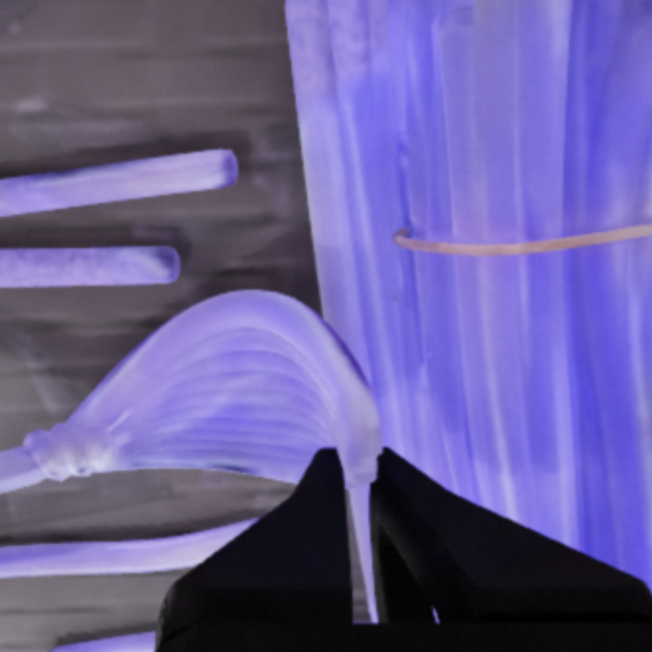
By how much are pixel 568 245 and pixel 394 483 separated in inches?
1.71

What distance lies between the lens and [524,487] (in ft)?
0.614

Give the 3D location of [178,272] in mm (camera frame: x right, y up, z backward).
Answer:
(-27, 10, -191)

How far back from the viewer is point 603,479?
0.183 metres

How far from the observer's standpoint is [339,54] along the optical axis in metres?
0.173

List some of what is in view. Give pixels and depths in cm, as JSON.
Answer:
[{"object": "purple petal", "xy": [201, 369], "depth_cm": 19.7}]

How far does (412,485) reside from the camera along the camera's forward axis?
0.153 meters

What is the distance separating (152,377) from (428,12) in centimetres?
8.1

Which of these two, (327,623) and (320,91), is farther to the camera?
(320,91)

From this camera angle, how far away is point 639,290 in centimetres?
16.1

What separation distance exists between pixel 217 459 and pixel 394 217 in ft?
0.191

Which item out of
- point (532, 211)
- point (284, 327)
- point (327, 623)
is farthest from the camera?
point (284, 327)

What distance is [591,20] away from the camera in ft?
0.489

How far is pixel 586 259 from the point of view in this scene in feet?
0.527

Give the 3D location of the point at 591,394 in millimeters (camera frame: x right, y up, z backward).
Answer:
(43, -11, -174)

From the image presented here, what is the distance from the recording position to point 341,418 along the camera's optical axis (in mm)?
178

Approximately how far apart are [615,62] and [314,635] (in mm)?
91

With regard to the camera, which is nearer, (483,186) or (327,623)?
(327,623)
